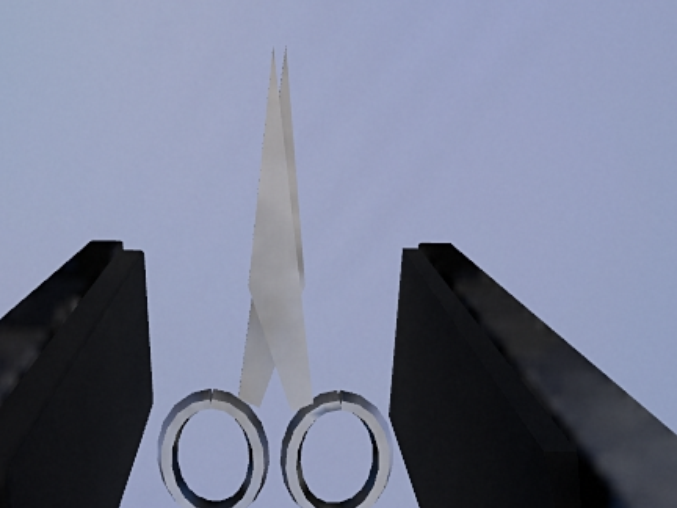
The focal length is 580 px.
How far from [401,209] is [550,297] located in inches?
1.26

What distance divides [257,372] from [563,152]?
6.5 centimetres

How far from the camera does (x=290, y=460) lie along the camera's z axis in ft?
0.36

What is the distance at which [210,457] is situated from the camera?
0.11 metres

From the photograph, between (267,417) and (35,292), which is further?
(267,417)

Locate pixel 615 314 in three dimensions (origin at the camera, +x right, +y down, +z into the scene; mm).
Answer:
(48, 11, 113)

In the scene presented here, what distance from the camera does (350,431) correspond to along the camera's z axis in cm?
11.5

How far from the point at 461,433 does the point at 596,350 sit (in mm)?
73

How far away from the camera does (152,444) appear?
0.11 meters

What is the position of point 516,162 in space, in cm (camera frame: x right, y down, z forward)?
(2.8, -1.5, 10.1)

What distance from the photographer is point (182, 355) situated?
0.10 meters

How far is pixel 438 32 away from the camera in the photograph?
9.3 cm

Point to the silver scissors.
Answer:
[271,314]

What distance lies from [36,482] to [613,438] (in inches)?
1.47

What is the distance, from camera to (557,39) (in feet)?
0.31

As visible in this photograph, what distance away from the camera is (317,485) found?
4.64 inches
